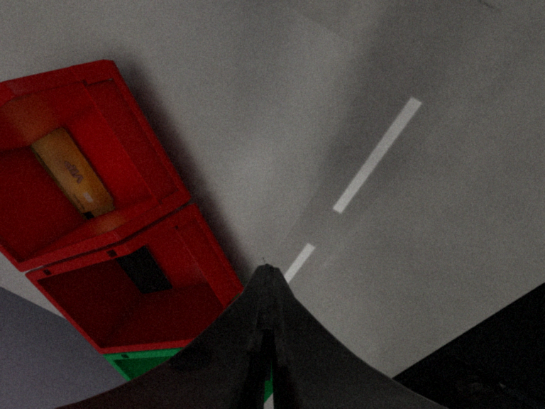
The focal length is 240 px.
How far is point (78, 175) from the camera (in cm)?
26.2
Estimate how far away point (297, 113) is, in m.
0.196
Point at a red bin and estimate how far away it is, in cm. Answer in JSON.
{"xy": [30, 199], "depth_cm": 25.1}
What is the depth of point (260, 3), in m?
0.169
